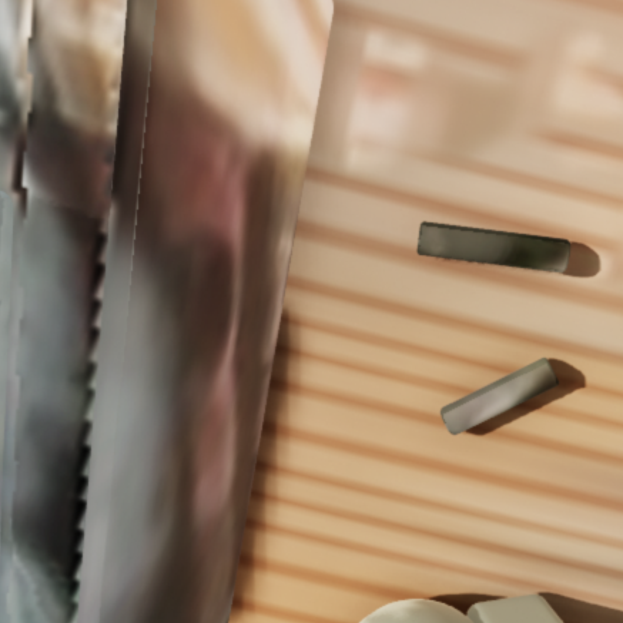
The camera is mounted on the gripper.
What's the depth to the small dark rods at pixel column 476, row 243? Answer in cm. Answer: 7.8 centimetres
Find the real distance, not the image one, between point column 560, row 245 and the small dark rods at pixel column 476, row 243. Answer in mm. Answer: 10 millimetres
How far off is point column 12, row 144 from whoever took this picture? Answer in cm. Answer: 8.8 centimetres
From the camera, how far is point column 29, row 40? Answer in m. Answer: 0.085 metres
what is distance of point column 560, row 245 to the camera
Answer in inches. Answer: 3.0 inches
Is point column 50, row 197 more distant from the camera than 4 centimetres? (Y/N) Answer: Y
